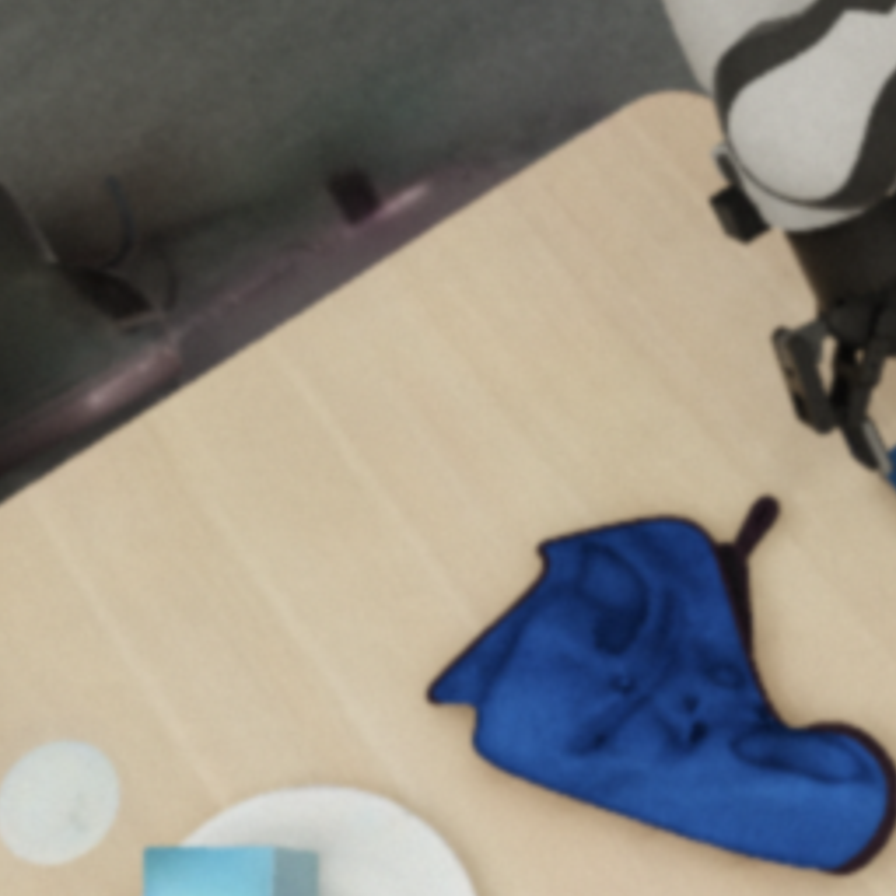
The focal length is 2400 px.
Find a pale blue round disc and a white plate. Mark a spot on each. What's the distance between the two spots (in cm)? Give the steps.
Pale blue round disc: pixel (43, 827), depth ≈ 140.0 cm
White plate: pixel (376, 876), depth ≈ 135.0 cm
Offset in the image plane ≈ 19.8 cm
Depth offset = 140.0 - 135.0 = 5.0 cm
Distance = sqrt(offset in the image plane^2 + depth offset^2) = sqrt(19.8^2 + 5.0^2) = 20.4 cm
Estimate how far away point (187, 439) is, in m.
1.526
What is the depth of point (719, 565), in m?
1.405
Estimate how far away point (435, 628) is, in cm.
143.2
